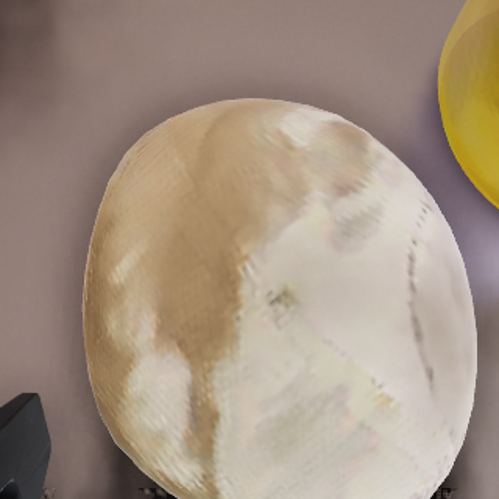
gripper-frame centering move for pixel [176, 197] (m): 0.02 left and 0.03 up
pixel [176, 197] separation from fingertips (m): 0.05
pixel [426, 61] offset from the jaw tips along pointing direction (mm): 87
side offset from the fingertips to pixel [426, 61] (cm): 4 right
